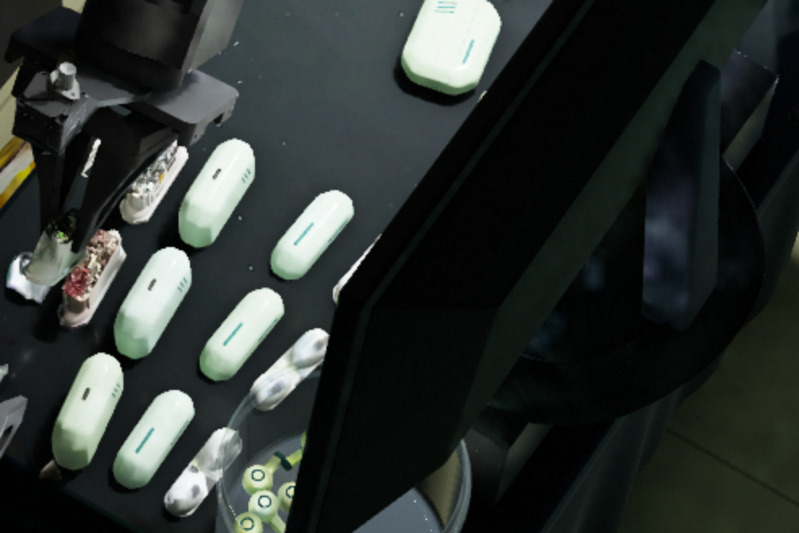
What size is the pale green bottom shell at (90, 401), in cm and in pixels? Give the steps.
Physical span ≈ 6.2 cm
Opposite edges: (61, 466), (111, 356)
Span in the image = √((111 - 61)² + (466 - 356)²) = 121 px
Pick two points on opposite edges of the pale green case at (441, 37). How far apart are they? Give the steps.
Physical span ≈ 4.5 cm
Opposite edges: (412, 26), (488, 57)
Span in the image = √((488 - 412)² + (57 - 26)²) = 82 px
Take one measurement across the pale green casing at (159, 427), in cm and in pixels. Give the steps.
Physical span ≈ 5.9 cm
Opposite edges: (121, 484), (183, 393)
Span in the image = √((183 - 121)² + (484 - 393)²) = 110 px
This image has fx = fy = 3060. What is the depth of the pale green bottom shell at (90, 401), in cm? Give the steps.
Depth = focal length · physical span / span in the image = 3060 · 6.2 / 121 = 156.8 cm
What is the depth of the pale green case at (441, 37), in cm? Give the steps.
Depth = focal length · physical span / span in the image = 3060 · 4.5 / 82 = 167.9 cm
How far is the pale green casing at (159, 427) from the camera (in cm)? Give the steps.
Depth = focal length · physical span / span in the image = 3060 · 5.9 / 110 = 164.1 cm
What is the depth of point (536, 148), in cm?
120.1
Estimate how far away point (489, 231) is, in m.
1.19
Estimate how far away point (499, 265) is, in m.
1.21
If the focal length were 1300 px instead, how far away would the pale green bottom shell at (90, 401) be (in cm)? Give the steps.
Depth = focal length · physical span / span in the image = 1300 · 6.2 / 121 = 66.6 cm
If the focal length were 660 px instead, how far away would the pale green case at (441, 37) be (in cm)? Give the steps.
Depth = focal length · physical span / span in the image = 660 · 4.5 / 82 = 36.2 cm
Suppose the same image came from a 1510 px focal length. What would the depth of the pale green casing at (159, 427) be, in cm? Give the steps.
Depth = focal length · physical span / span in the image = 1510 · 5.9 / 110 = 81.0 cm
